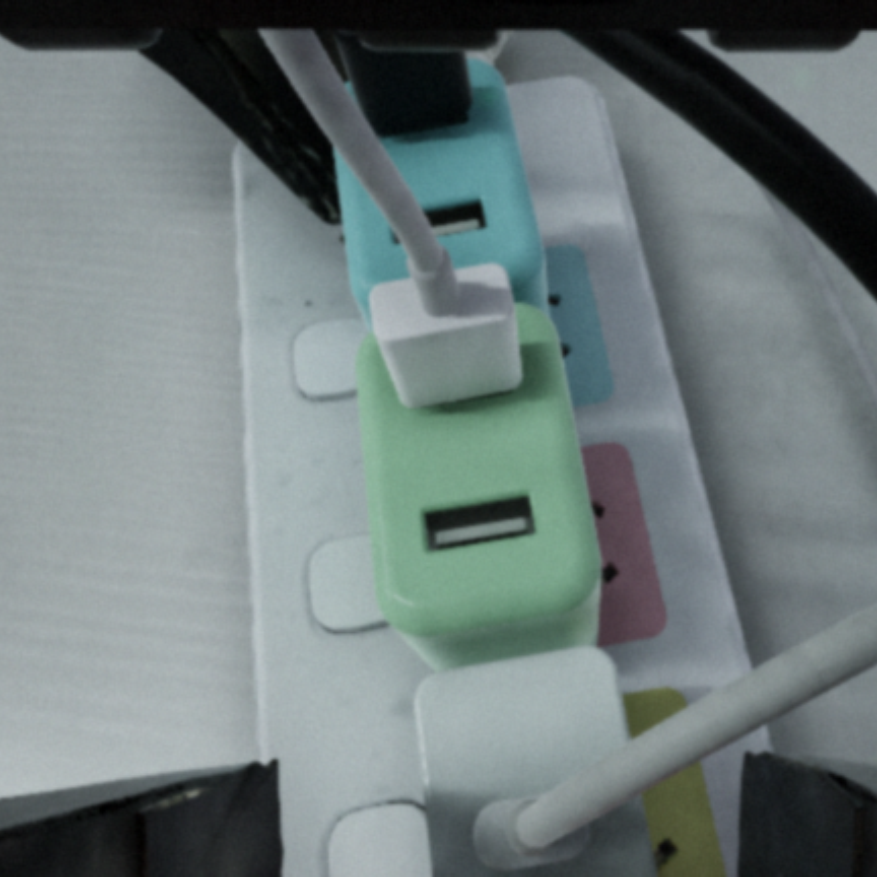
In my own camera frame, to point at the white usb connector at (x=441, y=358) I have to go up.
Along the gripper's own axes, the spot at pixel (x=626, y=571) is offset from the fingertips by 1.7 cm to the right, 1.4 cm up and 5.3 cm forward.
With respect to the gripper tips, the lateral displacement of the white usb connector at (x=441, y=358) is 0.8 cm to the left.
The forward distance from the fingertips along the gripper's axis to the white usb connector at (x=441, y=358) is 0.6 cm.
